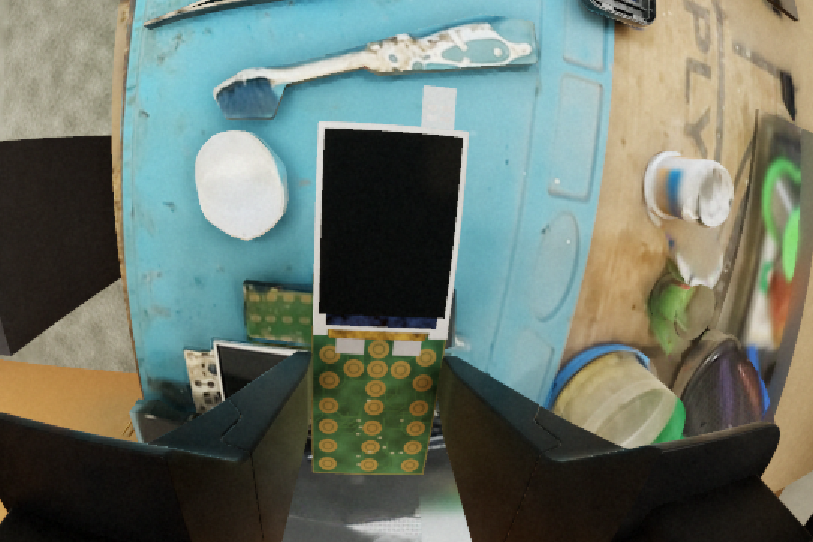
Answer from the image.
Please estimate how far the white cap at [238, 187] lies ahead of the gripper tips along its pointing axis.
7.7 cm

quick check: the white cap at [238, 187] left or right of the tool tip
left

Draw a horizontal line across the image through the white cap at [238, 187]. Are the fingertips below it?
yes

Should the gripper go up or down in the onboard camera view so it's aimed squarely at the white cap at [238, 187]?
up

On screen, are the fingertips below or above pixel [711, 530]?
above

